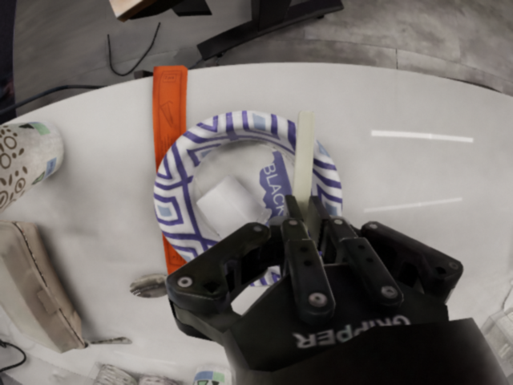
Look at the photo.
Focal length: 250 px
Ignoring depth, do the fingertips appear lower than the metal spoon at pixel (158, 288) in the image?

no

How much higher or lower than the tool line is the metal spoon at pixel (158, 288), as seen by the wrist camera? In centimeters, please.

down by 13.0 cm

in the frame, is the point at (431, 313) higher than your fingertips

no

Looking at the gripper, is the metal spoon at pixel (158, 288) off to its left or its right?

left

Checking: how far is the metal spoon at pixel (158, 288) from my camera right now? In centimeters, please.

around 26.4 cm

